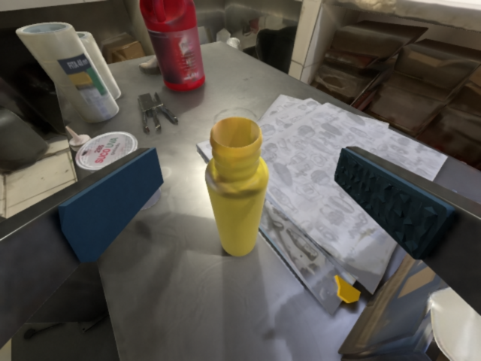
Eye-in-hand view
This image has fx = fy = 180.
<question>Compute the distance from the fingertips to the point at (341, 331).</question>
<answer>253 mm.</answer>
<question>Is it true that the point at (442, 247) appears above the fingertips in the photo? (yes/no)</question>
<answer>No.</answer>
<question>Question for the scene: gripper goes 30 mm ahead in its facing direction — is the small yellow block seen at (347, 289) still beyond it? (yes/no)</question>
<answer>Yes.</answer>
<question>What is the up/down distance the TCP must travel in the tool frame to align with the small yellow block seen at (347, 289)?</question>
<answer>Down 192 mm.</answer>
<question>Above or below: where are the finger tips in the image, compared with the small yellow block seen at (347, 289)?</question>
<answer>Above.</answer>
